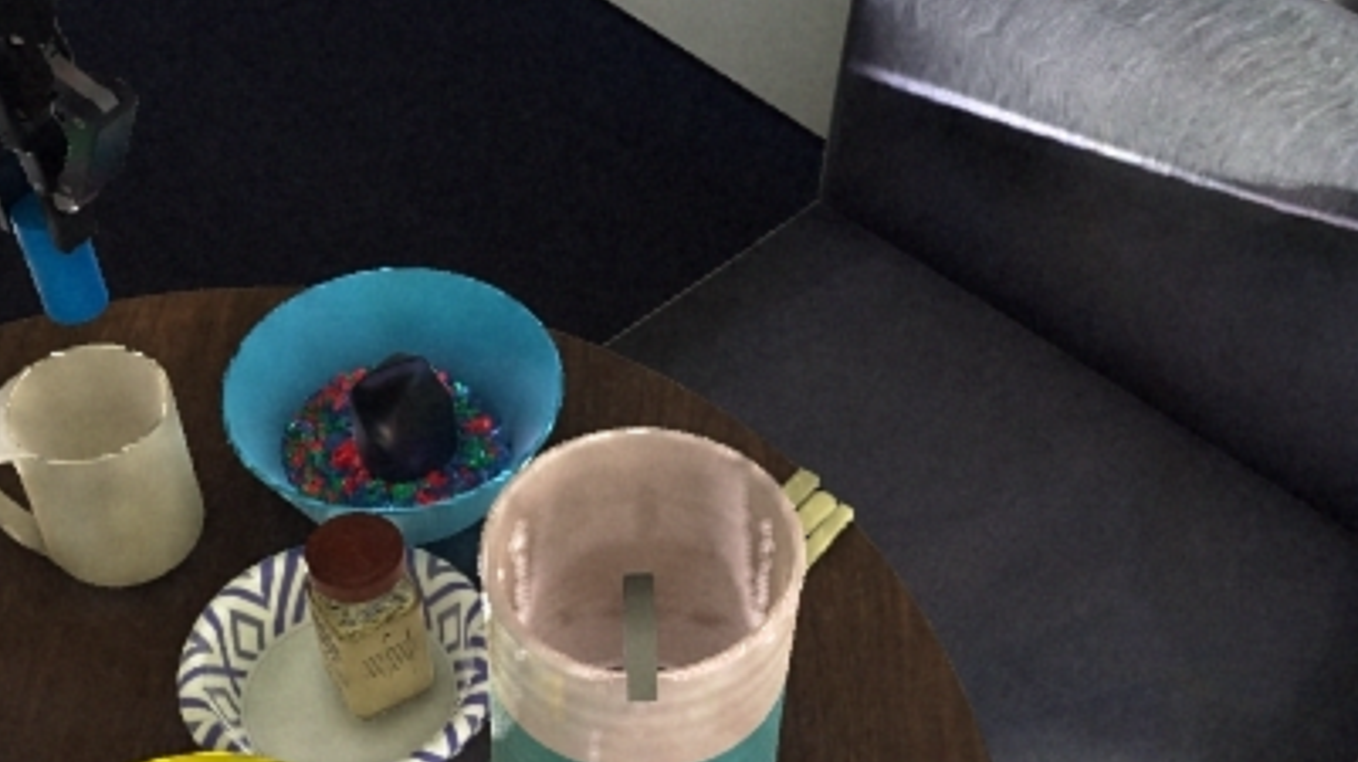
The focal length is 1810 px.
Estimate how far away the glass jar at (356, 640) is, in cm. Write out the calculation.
Real size ≈ 5.5 cm
Opposite edges: (319, 648), (426, 627)
Size in the image = √((426 − 319)² + (648 − 627)²) = 109 px
Distance from the camera = focal length × real size / size in the image = 1810 × 5.5 / 109 = 91.3 cm
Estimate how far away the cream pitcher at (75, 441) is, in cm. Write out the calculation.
Real size ≈ 12.0 cm
Opposite edges: (7, 386), (195, 540)
Size in the image = √((195 − 7)² + (540 − 386)²) = 243 px
Distance from the camera = focal length × real size / size in the image = 1810 × 12.0 / 243 = 89.4 cm
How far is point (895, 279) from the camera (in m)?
2.091
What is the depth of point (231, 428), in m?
0.919
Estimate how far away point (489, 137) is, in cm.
277.6
